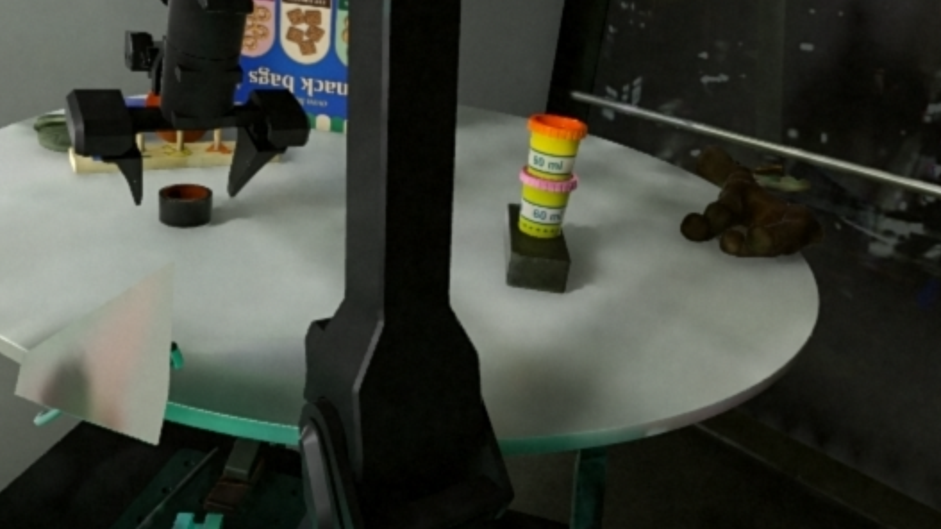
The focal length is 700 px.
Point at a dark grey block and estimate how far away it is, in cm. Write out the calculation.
Position in the image: (527, 258)
Endpoints: (503, 248), (567, 248)
Size in pixels = 567 - 503 = 64 px
Physical size ~ 5.5 cm
Depth = focal length * physical size / size in pixels = 700 * 5.5 / 64 = 60.2 cm
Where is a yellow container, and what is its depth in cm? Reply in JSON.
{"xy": [554, 163], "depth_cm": 59.2}
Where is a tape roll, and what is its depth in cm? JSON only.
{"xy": [174, 201], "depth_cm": 60.1}
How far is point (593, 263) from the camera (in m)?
0.652
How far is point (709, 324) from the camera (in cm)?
56.5
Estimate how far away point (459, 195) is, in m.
0.785
